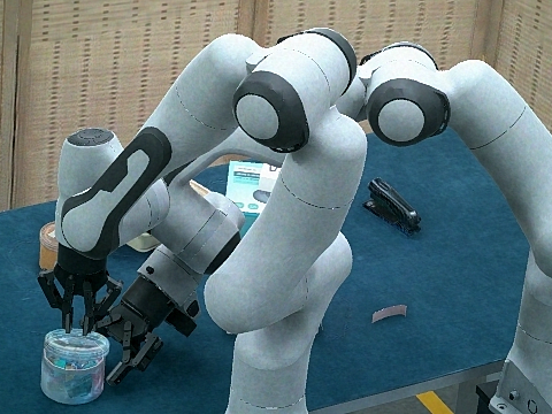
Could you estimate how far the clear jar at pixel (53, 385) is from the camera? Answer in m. 4.28m.
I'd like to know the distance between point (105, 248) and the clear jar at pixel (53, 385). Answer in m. 0.35m.
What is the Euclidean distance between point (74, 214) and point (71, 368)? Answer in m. 0.37m.
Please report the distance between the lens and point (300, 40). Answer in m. 3.84m.
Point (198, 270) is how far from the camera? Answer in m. 4.28m.
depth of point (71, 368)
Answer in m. 4.29m.
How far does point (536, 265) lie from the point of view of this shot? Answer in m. 4.29m.
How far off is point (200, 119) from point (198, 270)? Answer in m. 0.45m.
